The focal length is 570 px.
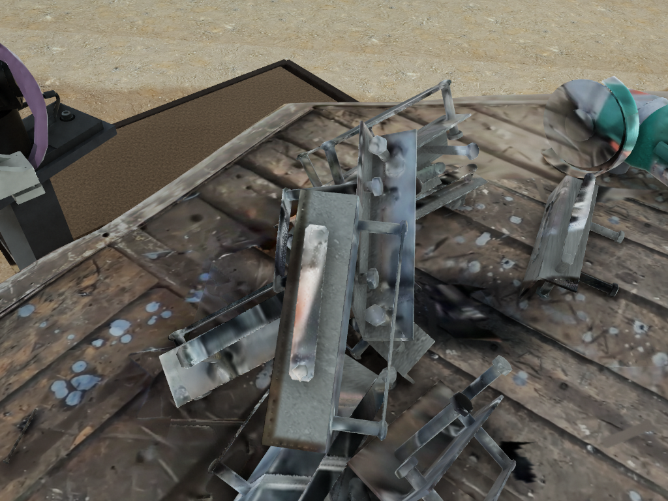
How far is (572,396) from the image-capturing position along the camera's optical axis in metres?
0.458

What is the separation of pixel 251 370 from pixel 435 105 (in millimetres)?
474

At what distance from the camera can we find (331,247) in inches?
14.63

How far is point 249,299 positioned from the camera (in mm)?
452

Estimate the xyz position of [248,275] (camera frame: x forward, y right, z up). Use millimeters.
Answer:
(538, -80, -24)

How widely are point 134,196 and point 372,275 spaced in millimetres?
762

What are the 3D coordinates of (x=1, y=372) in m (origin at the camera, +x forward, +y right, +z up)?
(0.454, -0.265, -0.097)

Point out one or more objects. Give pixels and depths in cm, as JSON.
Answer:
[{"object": "angle grinder", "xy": [575, 128], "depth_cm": 64.4}, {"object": "grey metal bracket", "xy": [304, 416], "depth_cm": 34.5}]

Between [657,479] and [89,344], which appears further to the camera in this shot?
[89,344]

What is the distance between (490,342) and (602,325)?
0.348 ft

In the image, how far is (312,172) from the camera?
51.1cm

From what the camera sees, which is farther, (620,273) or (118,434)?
(620,273)

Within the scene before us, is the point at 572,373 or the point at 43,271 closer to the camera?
the point at 572,373

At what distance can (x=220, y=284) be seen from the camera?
0.530 m

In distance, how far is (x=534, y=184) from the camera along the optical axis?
25.76 inches

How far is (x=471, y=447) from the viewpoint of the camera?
42.6 centimetres

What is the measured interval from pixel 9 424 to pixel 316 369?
0.248 meters

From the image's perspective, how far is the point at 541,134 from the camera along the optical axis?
73.9 centimetres
